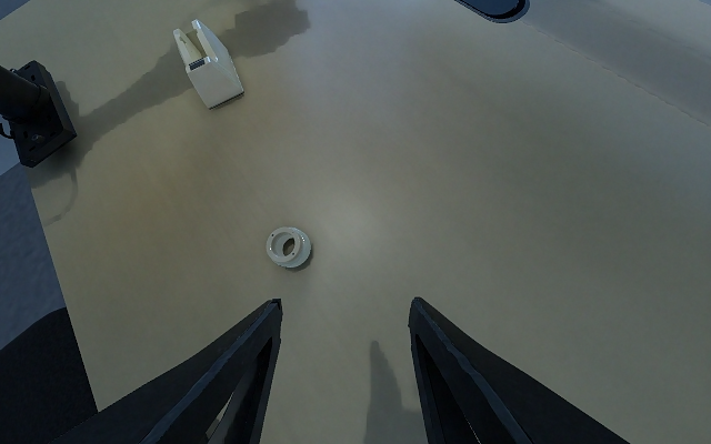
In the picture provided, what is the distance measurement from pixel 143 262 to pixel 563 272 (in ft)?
1.574

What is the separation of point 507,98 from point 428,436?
1.129ft

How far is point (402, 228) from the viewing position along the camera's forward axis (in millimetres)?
252

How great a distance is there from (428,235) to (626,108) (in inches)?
10.58

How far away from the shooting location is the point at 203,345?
0.248 metres

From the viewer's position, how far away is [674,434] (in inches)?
7.03

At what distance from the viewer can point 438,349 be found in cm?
6.3

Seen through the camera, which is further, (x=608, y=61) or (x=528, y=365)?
(x=608, y=61)

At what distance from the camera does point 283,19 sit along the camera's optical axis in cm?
36.9

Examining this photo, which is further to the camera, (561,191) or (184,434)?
(561,191)

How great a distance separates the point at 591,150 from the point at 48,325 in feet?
3.799

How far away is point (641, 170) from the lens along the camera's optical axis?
0.233 meters

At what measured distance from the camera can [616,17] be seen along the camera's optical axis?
0.285m

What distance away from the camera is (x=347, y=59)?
0.328 meters

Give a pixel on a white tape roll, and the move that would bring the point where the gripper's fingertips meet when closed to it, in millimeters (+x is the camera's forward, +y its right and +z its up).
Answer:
(306, 245), offset (150, -50, 11)

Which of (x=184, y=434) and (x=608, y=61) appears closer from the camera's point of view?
(x=184, y=434)

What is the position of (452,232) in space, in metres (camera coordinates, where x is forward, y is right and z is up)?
(0.243, 0.106, -0.012)

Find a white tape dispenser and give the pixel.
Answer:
[199, 47]

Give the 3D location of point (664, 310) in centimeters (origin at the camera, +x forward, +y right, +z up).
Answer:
(20.0, 27.8, -7.9)
